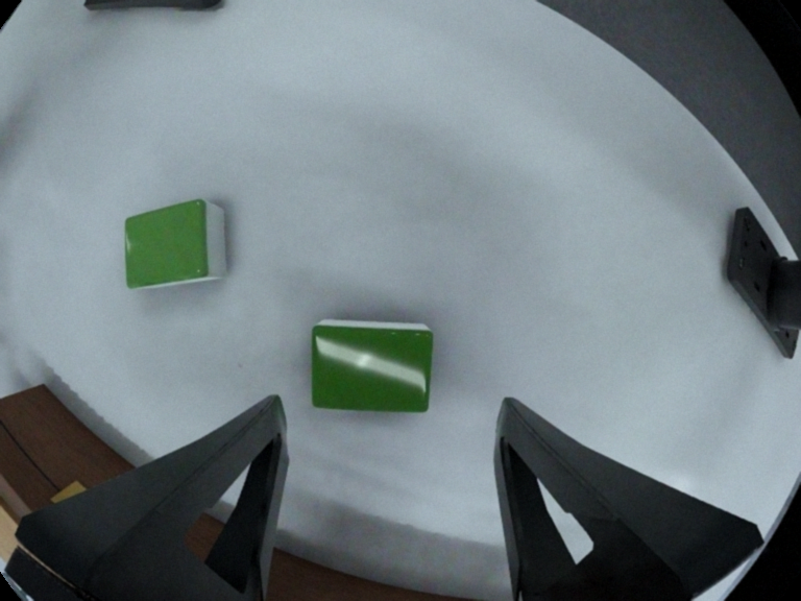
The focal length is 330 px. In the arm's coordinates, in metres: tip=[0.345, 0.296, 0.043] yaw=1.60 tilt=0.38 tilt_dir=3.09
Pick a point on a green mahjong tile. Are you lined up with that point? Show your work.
Green mahjong tile: at (350, 350)
Going straight down, the gripper lands at: (386, 378)
Error right in the picture: about -0.016 m
Error up in the picture: about 0.012 m
Picture right, in the arm's axes = (cos(yaw), sin(yaw)) = (cos(1.60), sin(1.60)) = (-0.029, 1.000)
Picture up, in the arm's axes = (-sin(yaw), cos(yaw)) = (-1.000, -0.029)
Move = error right * picture right + error up * picture up = -0.016 * (-0.029, 1.000) + 0.012 * (-1.000, -0.029) = (-0.012, -0.016) m
Target = tip + move = (0.345, 0.296) + (-0.012, -0.016) = (0.333, 0.280) m
Length of the move = sqrt((-0.012)^2 + (-0.016)^2) = 0.02000 m
Lined up (within 0.02 m)? 0.02000 >= 0.02, so no
